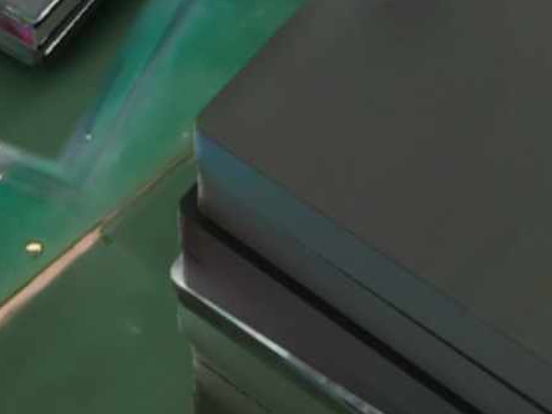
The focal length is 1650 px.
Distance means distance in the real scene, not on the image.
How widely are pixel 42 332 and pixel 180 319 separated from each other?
0.806 feet

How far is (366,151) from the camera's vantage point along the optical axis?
0.493 m

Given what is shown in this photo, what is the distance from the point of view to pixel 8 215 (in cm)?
86.0

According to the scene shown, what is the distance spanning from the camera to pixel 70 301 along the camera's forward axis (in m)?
0.836

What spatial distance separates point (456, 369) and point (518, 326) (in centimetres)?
3.7

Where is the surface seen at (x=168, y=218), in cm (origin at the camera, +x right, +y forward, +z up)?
(-5.6, 86.2, -0.6)

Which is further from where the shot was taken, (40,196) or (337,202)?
(40,196)

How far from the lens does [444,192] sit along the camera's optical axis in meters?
0.487

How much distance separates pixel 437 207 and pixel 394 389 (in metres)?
0.072

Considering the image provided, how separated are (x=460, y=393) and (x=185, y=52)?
446 millimetres

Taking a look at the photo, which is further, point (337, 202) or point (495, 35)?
point (495, 35)

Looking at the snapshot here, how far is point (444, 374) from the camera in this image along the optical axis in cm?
50.5

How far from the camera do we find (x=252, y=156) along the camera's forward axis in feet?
1.611

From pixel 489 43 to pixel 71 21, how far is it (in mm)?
427

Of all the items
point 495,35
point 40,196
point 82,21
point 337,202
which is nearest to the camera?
point 337,202

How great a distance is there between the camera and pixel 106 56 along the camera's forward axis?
913 millimetres

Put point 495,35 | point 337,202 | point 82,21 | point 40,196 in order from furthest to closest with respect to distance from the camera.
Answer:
point 82,21
point 40,196
point 495,35
point 337,202

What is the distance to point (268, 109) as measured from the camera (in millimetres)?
500

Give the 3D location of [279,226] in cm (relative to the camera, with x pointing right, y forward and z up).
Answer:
(0.1, 50.6, -0.6)

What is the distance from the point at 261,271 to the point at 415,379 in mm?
60

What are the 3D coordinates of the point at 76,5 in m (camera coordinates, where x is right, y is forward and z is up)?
(-0.107, 0.879, 0.108)

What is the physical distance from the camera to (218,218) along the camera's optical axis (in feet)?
1.746
